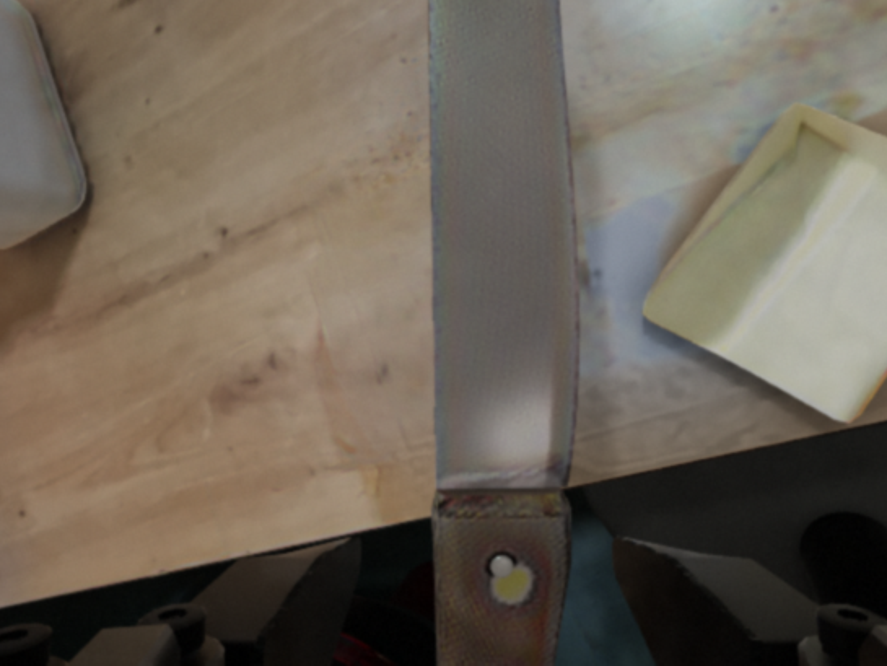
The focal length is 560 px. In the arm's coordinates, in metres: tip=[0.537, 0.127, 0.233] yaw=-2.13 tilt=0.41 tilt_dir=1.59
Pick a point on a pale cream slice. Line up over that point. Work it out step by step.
Pale cream slice: at (835, 243)
Where the gripper would land: (596, 363)
Gap right in the image ~ 0.097 m
Gap up in the image ~ 0.063 m
Image right, in the arm's axes = (cos(yaw), sin(yaw)) = (cos(-2.13), sin(-2.13)) = (-0.531, -0.848)
Image up, in the arm's axes = (-sin(yaw), cos(yaw)) = (0.848, -0.531)
Move = gap right * image right + gap up * image up = 0.097 * (-0.531, -0.848) + 0.063 * (0.848, -0.531) = (0.002, -0.116) m
Target = tip + move = (0.537, 0.127) + (0.002, -0.116) = (0.539, 0.011) m
Distance to move = sqrt(0.002**2 + (-0.116)**2) = 0.116 m
Lined up already (within 0.02 m)? 0.116 >= 0.02, so no
